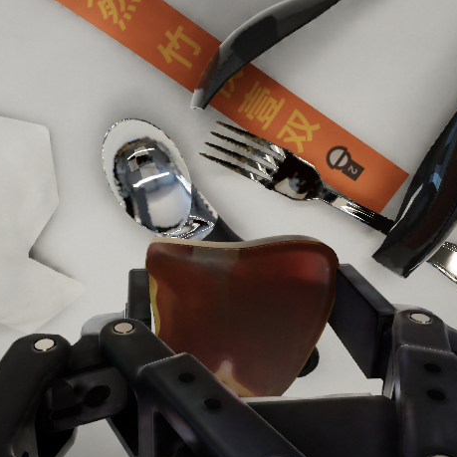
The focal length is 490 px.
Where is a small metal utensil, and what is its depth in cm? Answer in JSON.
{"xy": [292, 185], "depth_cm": 26.7}
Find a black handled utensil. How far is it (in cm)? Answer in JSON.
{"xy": [175, 210], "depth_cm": 25.4}
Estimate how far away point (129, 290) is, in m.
0.145
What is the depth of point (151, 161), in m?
0.259
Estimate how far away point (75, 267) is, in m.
0.281
